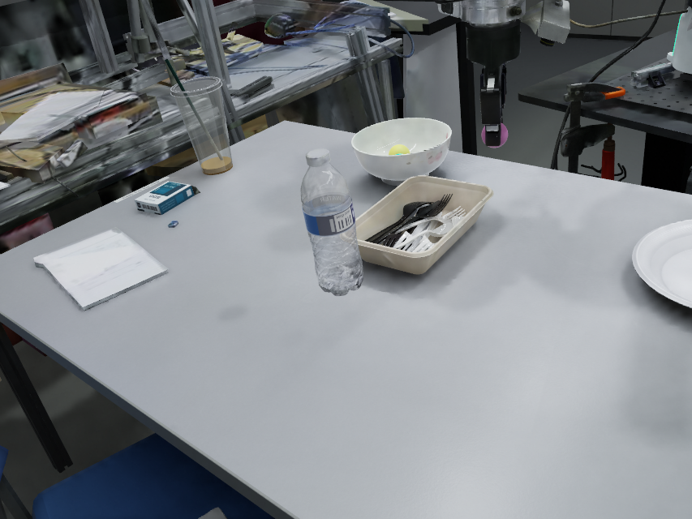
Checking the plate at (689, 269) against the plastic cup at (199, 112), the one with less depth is the plate.
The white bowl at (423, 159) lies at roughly 1.092m from the camera.
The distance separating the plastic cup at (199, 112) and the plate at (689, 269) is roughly 0.874m.
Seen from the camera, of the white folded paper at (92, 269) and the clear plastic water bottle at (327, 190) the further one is the white folded paper.
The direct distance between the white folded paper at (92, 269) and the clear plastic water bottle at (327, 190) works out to 0.456m.
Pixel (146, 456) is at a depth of 1.102m.
